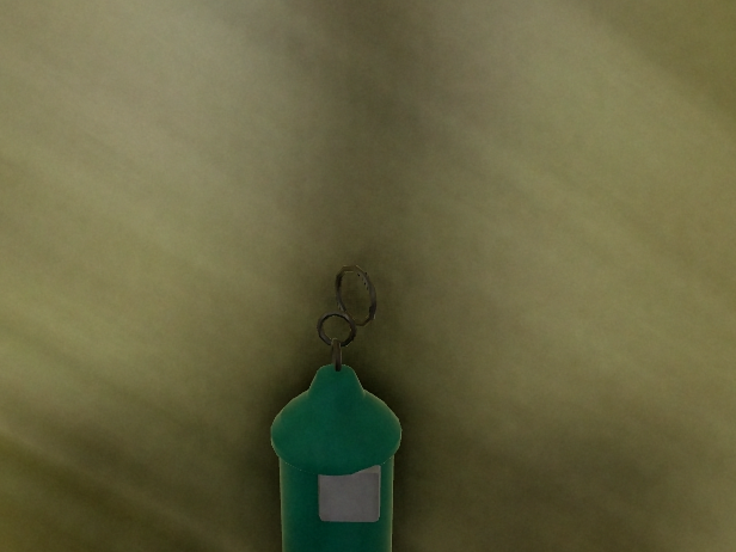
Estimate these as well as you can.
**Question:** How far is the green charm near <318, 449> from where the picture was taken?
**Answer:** 9 cm.

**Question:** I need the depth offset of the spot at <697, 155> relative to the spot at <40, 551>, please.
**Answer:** -2 cm.

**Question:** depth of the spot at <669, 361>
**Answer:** 11 cm.

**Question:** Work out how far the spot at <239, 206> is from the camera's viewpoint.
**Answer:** 10 cm.

